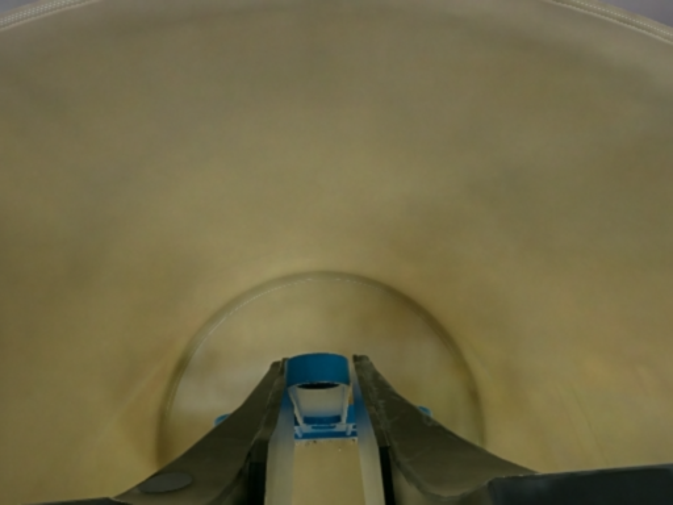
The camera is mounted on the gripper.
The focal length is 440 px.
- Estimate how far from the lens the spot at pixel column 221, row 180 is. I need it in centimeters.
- 12.6 centimeters or so.
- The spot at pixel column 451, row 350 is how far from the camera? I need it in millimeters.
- Its depth is about 293 millimeters.
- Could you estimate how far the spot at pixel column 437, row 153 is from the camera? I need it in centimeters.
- It's about 11.4 centimeters away.
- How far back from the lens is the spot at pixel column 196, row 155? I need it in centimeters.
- It's roughly 10.9 centimeters from the lens.
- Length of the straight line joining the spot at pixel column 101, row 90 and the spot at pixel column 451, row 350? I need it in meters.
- 0.263 meters
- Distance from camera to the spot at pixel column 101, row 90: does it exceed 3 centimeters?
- Yes
